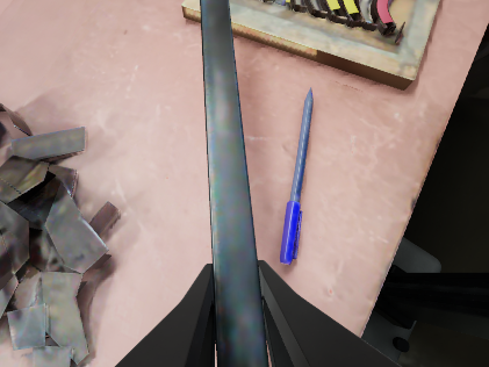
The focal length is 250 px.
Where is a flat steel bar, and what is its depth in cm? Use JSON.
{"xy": [231, 213], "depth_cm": 11.4}
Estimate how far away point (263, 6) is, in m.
0.246
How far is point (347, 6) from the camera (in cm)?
23.2
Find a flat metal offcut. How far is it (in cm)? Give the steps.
Pixel: (58, 365)
Edge pixels: (32, 362), (70, 362)
Size in the image = 70 - 32 = 38 px
Real size ≈ 2.5 cm
Distance from the camera = focal length * real size / size in the image = 250 * 2.5 / 38 = 16.4 cm
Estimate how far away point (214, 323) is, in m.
0.099
